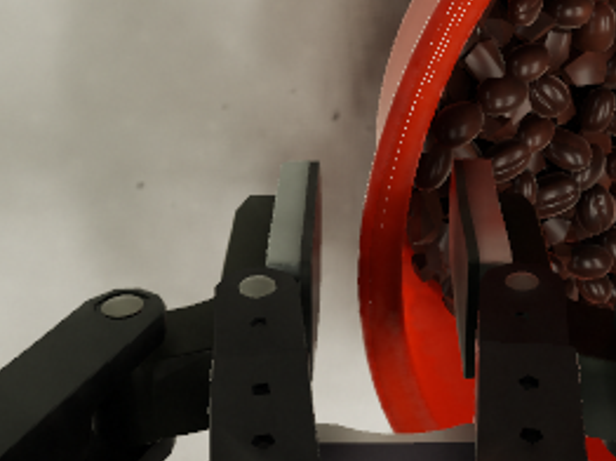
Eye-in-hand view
**Question:** How much distance separates the camera from the spot at pixel (318, 368) in mm? Just the number.
**Answer:** 266

**Question:** Please tell me whether the spot at pixel (577, 309) or the spot at pixel (191, 147) is farther from the camera.
**Answer:** spot at pixel (191, 147)

**Question:** What's the distance from my viewpoint to the spot at pixel (513, 441) in mm? Just the number.
**Answer:** 135

**Question:** Depth reading at the spot at pixel (419, 205) in mm? Just the number.
**Answer:** 228

